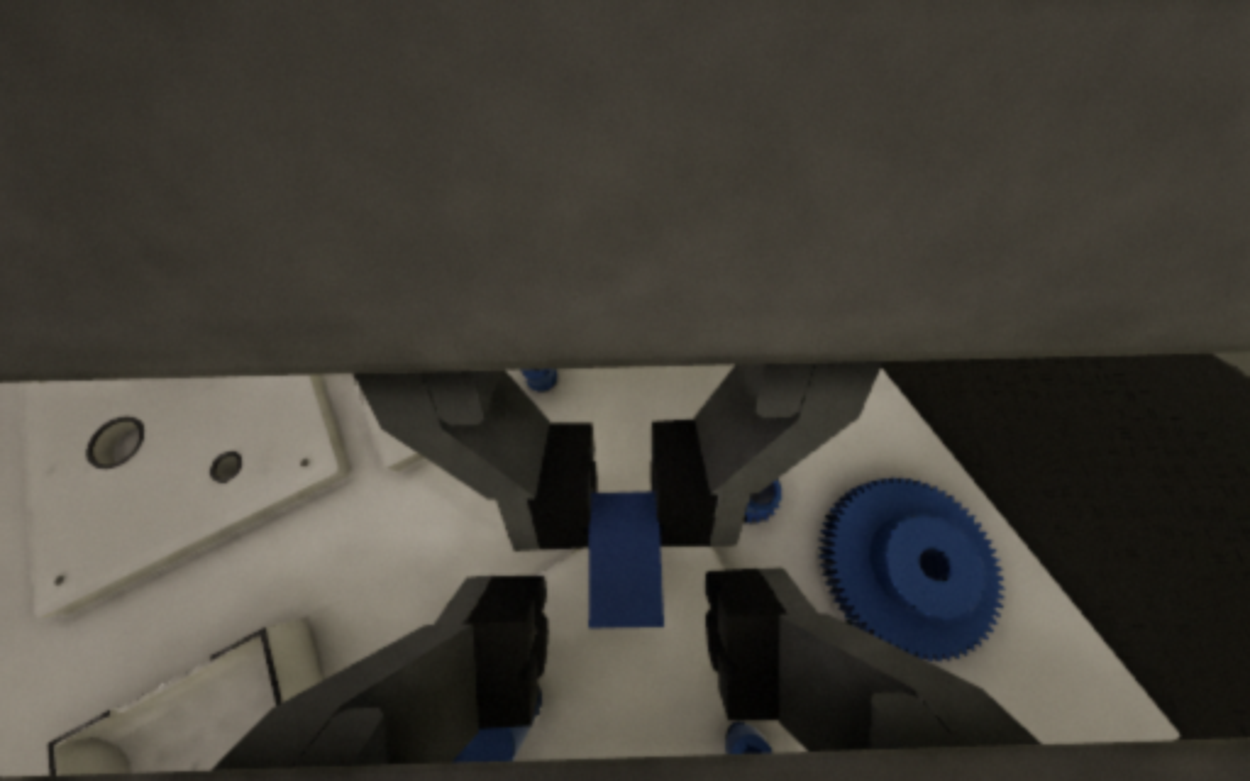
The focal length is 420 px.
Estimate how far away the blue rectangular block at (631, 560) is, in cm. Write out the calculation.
Actual size ≈ 1.2 cm
Edge pixels: (588, 560), (661, 560)
Size in pixels = 661 - 588 = 73 px
Depth = focal length · actual size / size in pixels = 420 · 1.2 / 73 = 6.9 cm
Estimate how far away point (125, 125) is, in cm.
2.8
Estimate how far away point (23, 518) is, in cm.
17.0
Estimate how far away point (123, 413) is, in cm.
17.6
